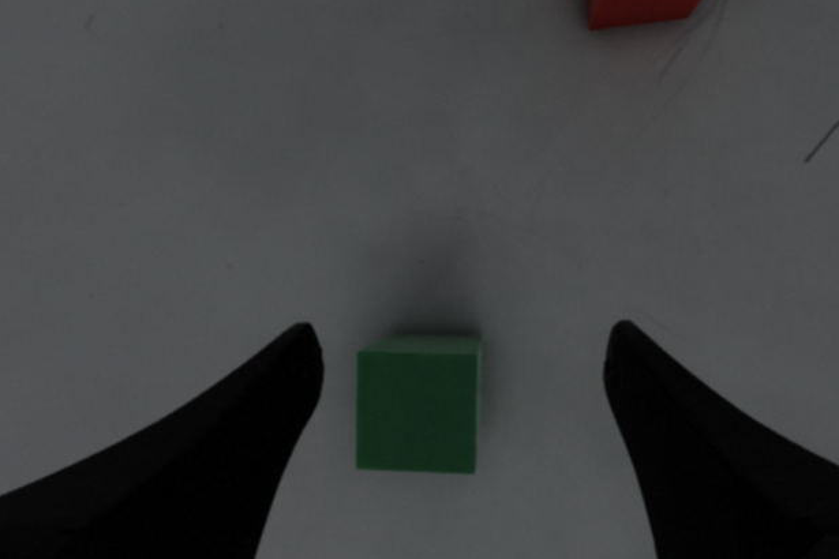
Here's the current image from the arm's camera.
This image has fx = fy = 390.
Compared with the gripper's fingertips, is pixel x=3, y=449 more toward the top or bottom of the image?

Bottom.

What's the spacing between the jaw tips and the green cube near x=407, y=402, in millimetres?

53 millimetres.

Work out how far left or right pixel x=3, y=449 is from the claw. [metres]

0.268 metres left.

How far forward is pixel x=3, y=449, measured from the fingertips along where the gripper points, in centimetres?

4.6 centimetres.

